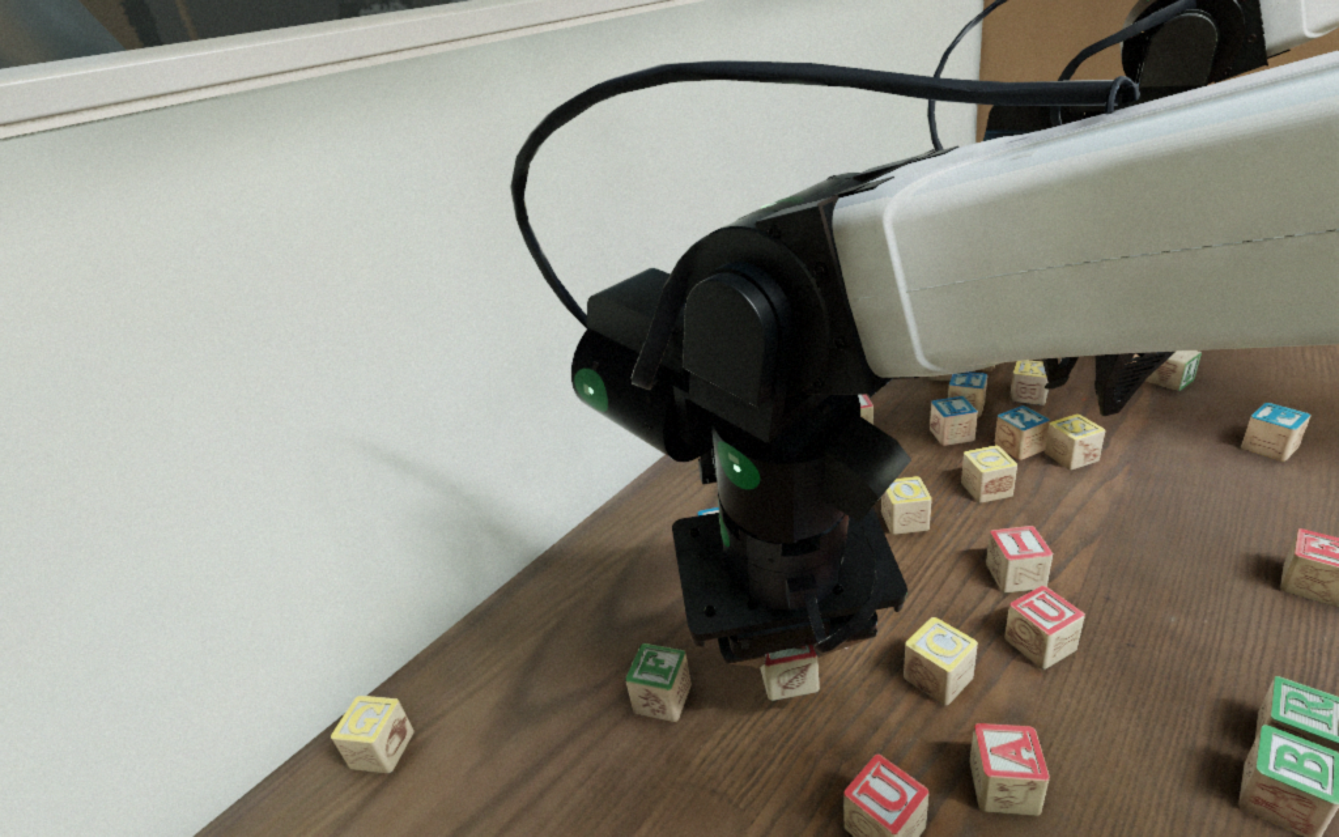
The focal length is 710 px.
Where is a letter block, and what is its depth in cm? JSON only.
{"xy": [1291, 768], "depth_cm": 33.0}
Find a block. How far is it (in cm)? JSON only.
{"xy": [364, 738], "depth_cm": 41.3}
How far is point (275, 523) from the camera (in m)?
0.40
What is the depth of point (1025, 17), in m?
1.00
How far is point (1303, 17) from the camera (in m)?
0.38
